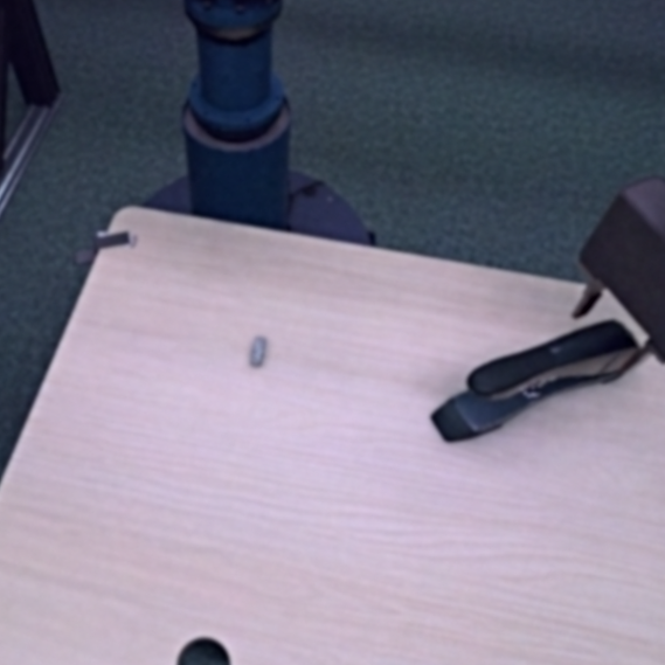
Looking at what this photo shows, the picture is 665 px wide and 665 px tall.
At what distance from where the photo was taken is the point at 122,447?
67.3 cm

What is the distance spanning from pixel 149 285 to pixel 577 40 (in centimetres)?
191.1

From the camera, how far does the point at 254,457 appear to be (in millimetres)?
683

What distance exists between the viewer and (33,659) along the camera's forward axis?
0.552m

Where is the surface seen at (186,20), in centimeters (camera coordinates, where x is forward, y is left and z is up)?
(214.9, 47.2, 98.1)

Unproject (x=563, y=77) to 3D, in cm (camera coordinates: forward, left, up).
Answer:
(213.0, -65.9, 73.3)

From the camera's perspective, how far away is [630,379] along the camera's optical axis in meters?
0.784

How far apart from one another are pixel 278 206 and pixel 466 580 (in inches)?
26.38

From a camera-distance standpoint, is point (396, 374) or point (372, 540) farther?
point (396, 374)

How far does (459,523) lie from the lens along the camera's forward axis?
67.1 centimetres

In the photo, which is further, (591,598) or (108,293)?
(108,293)

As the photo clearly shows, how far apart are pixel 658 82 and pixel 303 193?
1.296 m

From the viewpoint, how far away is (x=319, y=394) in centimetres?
73.2

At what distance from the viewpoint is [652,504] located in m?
0.705

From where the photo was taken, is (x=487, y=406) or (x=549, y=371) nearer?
(x=549, y=371)

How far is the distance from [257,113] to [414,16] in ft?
4.925

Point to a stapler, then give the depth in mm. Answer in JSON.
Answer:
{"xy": [459, 414], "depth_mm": 720}

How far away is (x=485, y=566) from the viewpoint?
650 millimetres
